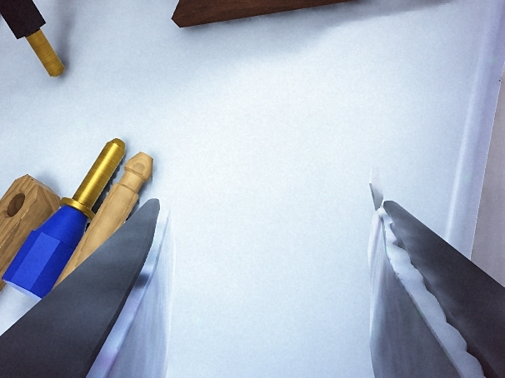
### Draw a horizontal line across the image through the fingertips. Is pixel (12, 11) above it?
Yes.

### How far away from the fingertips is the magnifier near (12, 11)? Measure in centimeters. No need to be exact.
It's 24 cm.

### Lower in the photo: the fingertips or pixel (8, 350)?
In the photo, pixel (8, 350) appears lower than the fingertips.

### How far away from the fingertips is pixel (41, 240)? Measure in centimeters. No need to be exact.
It's 15 cm.

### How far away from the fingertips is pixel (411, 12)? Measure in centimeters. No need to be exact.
It's 14 cm.

